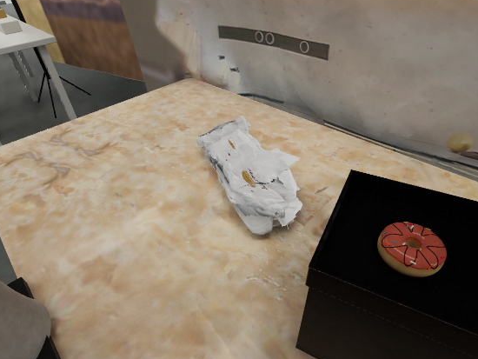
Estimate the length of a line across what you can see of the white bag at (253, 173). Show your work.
Actual span ≈ 14.7 cm
Endpoints: (225, 190), (289, 154)
Span in pixels = √((289 - 225)² + (190 - 154)²) = 73 px
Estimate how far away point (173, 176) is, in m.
0.641
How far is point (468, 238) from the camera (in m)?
0.295
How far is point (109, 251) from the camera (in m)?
0.497
